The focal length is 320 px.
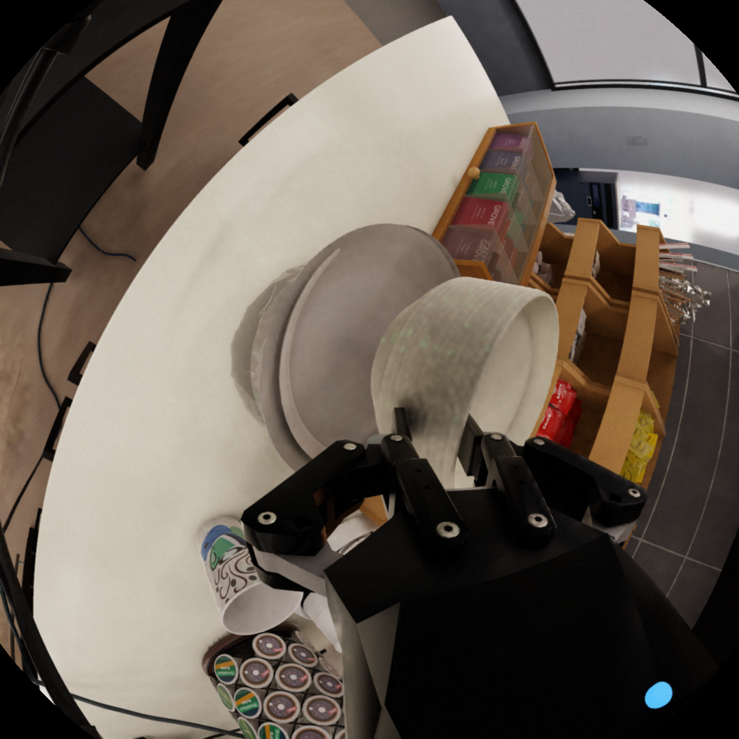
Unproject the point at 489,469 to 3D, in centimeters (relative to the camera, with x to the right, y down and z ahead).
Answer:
(4.4, 3.7, 10.7)

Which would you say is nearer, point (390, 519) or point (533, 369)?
point (390, 519)

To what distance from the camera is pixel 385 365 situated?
180mm

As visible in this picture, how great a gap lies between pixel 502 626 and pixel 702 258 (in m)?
0.91

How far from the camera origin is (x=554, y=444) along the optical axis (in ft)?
0.38

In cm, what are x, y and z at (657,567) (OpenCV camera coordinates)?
(47.2, 32.4, 29.0)

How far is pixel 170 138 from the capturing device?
0.72 metres

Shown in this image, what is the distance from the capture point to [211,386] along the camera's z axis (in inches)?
10.12

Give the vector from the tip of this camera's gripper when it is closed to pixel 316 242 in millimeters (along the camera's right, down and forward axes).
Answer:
(-84, -154, 120)

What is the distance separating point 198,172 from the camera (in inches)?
32.85

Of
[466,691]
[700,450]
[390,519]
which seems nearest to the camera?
[466,691]

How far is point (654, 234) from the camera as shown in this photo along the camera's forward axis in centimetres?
37.7

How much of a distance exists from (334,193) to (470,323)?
0.733 feet

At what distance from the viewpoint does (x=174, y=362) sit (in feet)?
0.75

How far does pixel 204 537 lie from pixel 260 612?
0.10 metres

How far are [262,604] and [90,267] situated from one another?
1.05 metres

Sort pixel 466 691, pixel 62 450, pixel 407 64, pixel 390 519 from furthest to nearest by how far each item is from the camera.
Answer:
pixel 407 64 > pixel 62 450 > pixel 390 519 > pixel 466 691

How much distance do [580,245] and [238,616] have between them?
0.74 metres

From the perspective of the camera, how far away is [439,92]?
0.34m

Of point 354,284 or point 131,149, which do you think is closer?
point 354,284

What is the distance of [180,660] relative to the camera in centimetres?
27.1

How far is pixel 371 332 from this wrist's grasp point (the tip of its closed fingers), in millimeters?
135

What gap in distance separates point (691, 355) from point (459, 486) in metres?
0.62

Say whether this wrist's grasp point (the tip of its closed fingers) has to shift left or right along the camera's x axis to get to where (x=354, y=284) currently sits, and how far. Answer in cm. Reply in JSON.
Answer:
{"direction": "left", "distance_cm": 4.4}

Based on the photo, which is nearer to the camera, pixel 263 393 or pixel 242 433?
pixel 263 393

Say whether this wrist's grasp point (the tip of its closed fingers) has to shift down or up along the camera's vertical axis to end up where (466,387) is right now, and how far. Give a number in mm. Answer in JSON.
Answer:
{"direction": "up", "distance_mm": 21}

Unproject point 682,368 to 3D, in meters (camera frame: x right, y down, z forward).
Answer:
(0.603, -0.003, 0.398)
